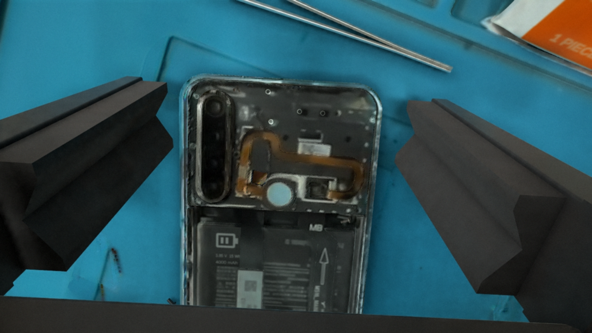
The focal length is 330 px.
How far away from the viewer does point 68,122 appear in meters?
0.063

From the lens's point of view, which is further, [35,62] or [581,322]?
[35,62]

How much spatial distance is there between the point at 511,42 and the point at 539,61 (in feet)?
0.043

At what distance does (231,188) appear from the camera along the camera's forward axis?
0.123m

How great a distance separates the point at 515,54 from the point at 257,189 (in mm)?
109

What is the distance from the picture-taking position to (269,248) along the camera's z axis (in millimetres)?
129

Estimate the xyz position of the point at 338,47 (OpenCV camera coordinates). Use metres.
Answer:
(0.016, -0.045, 0.122)

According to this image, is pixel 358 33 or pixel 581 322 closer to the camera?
pixel 581 322

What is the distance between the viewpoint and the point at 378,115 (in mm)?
120

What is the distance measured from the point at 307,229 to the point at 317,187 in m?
0.017

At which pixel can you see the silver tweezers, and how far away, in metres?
(286,13), 0.111 metres

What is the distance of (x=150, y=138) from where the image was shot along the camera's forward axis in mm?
94

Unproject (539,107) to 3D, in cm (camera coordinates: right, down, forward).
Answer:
(9.6, -2.3, 12.8)

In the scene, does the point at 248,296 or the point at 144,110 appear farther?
the point at 248,296

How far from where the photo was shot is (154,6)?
4.67 inches

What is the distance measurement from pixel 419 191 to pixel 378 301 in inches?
2.99

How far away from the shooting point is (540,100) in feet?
0.418

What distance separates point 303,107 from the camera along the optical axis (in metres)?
0.118

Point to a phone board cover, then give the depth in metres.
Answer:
[283, 149], 0.121 metres
